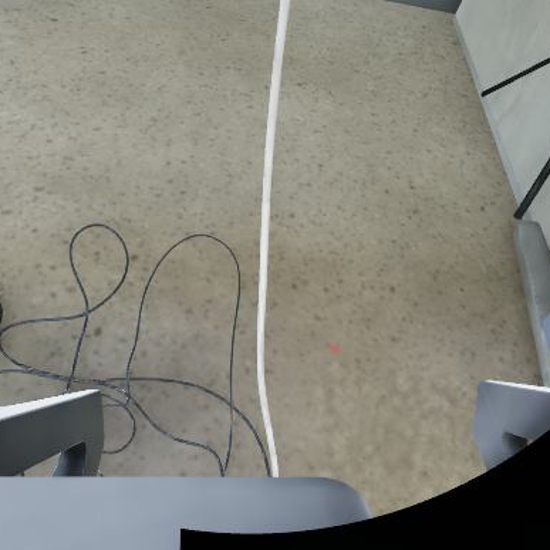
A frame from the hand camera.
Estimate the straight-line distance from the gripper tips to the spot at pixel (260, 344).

The spot at pixel (260, 344) is 40.8 centimetres away.

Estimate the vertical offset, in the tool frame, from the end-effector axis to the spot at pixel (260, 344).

It's 13.8 centimetres down.

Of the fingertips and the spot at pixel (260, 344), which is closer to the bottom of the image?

The fingertips are nearer the bottom of the image than the spot at pixel (260, 344).

